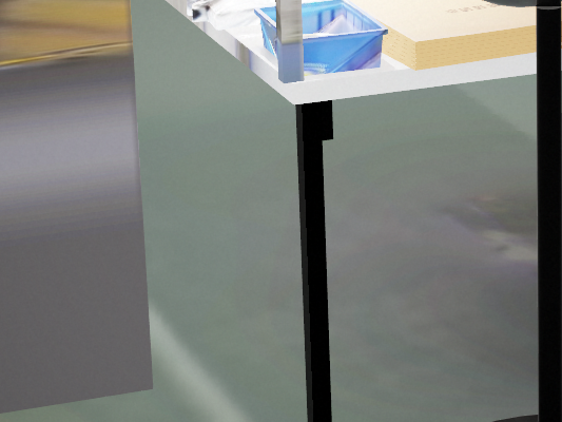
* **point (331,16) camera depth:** 448 cm
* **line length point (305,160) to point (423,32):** 31 cm
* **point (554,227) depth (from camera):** 415 cm
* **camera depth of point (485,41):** 430 cm
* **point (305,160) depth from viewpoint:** 428 cm
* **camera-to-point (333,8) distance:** 448 cm
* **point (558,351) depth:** 423 cm
